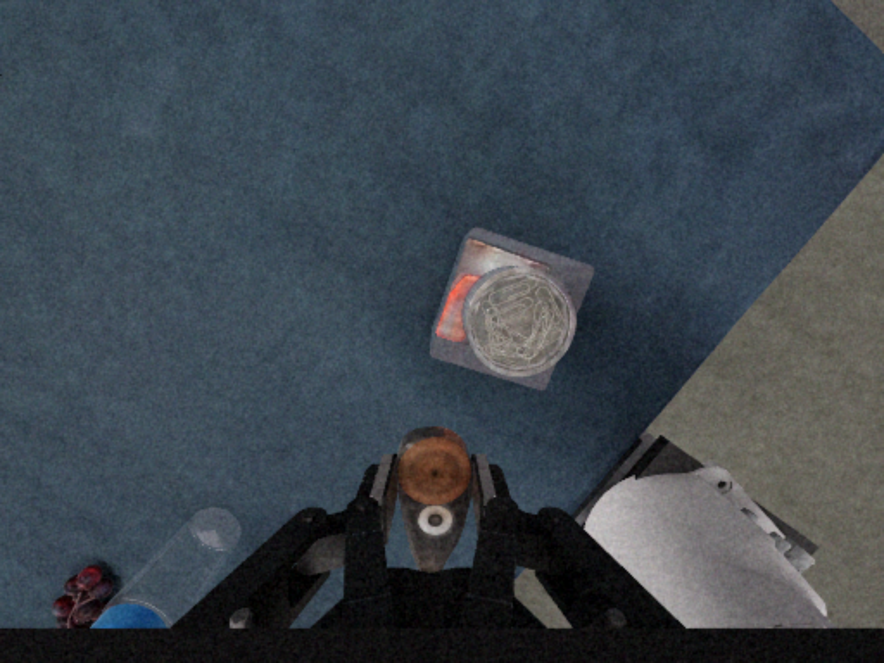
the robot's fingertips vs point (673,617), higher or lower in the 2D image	higher
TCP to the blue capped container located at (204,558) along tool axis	4 in
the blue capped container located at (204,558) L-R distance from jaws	left 8 in
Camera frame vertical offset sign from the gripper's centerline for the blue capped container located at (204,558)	down
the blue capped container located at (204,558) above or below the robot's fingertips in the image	below
